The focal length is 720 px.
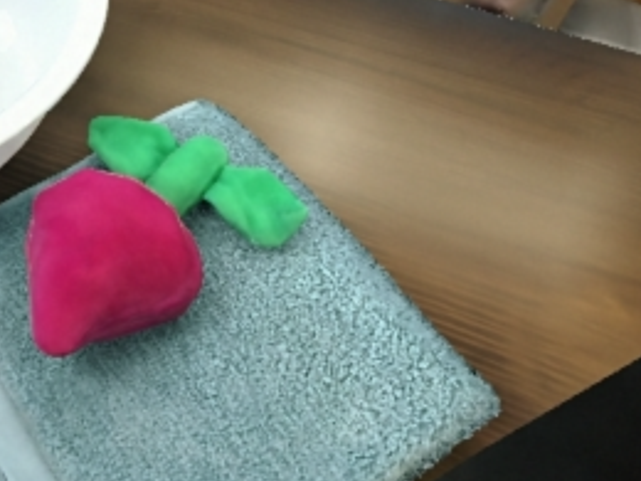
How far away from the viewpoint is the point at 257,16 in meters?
0.38

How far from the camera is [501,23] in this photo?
0.41 meters

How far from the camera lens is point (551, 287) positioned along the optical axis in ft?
1.06

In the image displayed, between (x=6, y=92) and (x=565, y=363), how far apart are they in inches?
10.23

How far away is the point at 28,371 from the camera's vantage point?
229 mm

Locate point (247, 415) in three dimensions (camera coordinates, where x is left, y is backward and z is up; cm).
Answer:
(2.5, -23.8, -5.6)

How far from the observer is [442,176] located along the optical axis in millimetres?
345

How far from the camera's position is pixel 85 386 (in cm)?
23.3

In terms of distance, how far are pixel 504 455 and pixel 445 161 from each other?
0.30m

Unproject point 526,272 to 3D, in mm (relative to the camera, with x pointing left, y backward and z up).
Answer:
(-79, -325, -12)

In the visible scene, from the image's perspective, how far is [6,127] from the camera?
0.22 meters

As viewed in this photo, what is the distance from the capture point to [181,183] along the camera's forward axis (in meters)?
0.26

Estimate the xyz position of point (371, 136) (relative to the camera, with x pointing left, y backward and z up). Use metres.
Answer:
(-0.021, -0.350, 0.049)

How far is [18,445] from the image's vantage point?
214 mm
